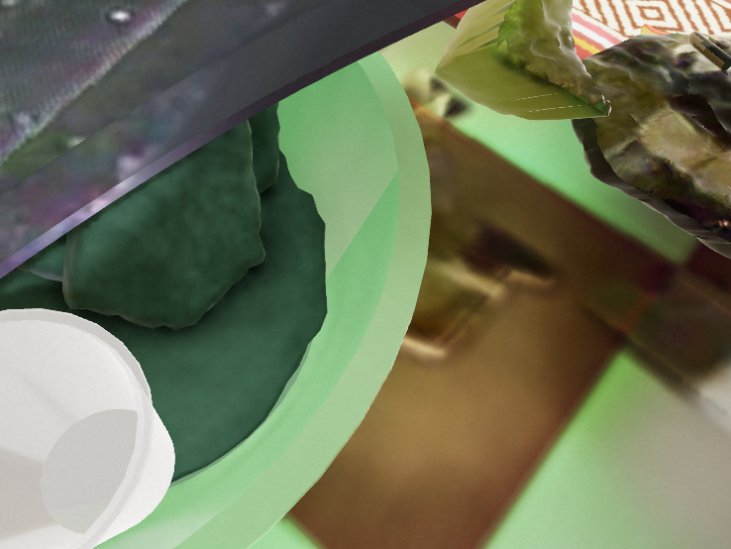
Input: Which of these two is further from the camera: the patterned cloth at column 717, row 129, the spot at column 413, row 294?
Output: The patterned cloth at column 717, row 129.
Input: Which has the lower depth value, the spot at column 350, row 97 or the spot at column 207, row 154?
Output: The spot at column 207, row 154.
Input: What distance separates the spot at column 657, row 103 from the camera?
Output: 24.9 centimeters.
